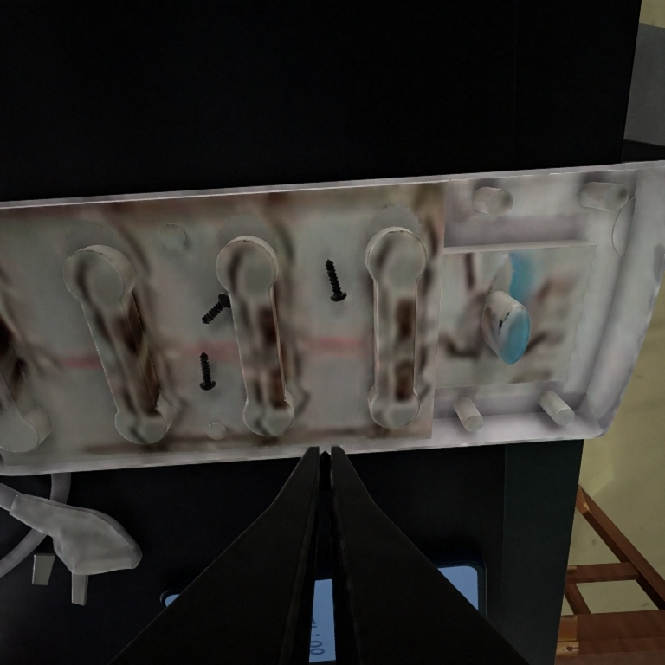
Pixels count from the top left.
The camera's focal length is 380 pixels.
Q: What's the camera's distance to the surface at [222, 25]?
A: 10.4cm.
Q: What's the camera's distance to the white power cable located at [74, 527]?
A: 15.1cm.
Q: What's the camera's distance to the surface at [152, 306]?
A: 11.8cm.
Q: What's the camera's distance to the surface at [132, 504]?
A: 17.8cm.
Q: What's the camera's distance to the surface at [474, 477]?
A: 17.1cm.
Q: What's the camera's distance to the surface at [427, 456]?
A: 16.6cm.
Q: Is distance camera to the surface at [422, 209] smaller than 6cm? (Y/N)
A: N.
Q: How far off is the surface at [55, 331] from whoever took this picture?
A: 12.0cm.
